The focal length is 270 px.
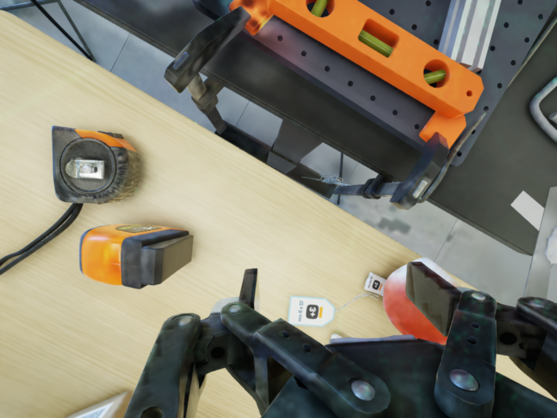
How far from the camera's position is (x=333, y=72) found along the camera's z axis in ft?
0.83

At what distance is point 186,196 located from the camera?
0.29 meters

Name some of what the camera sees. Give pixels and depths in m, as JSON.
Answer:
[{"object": "black measuring tape", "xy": [94, 168], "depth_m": 0.250}, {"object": "spirit level", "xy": [452, 93], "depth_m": 0.233}]

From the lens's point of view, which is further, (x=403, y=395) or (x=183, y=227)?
(x=183, y=227)

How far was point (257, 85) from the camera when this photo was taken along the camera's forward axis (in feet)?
0.85

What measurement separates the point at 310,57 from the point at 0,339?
0.42m

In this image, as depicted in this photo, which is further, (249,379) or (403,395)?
(249,379)

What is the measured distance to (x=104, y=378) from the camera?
295 millimetres

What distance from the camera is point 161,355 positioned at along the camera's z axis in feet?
0.28

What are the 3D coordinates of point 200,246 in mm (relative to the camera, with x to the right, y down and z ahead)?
(-84, 41, 293)

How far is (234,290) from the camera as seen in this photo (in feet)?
0.98

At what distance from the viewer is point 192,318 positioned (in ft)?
0.34

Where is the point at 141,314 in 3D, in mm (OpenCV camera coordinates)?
(-148, 114, 294)

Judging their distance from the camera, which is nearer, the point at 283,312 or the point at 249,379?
the point at 249,379

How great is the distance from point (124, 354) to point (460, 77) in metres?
0.43

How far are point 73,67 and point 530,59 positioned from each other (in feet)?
1.52

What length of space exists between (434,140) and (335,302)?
19.4 cm

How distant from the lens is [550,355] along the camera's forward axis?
94 millimetres
